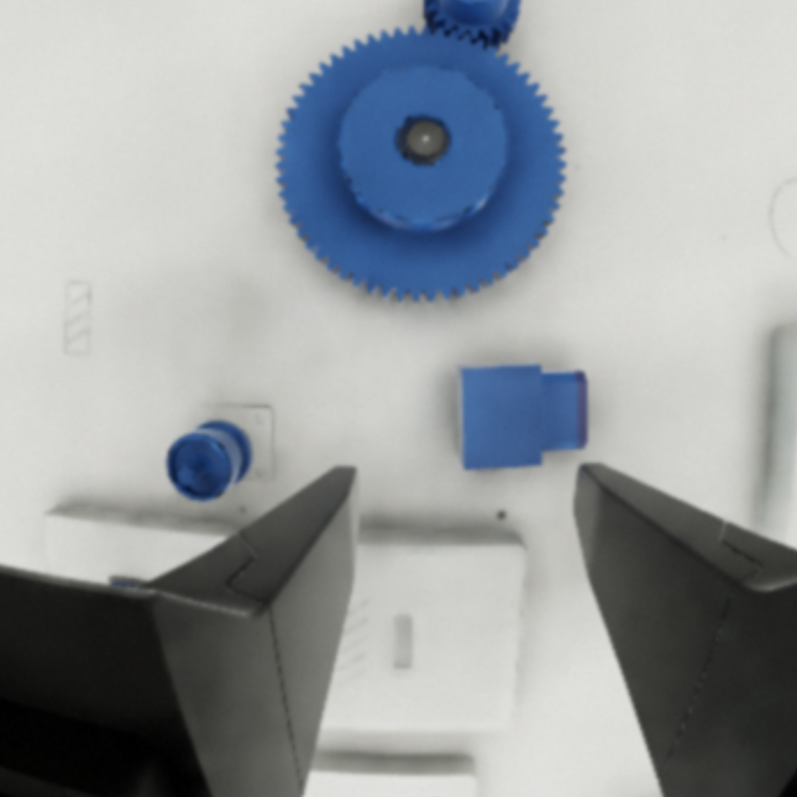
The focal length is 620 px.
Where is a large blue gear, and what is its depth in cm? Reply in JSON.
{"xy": [411, 224], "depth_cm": 12.0}
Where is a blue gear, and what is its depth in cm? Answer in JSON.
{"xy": [466, 8], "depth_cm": 12.1}
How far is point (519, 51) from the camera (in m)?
0.138
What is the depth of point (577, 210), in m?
0.137
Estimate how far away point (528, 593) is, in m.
0.135
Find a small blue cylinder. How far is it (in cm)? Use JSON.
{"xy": [194, 473], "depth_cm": 10.3}
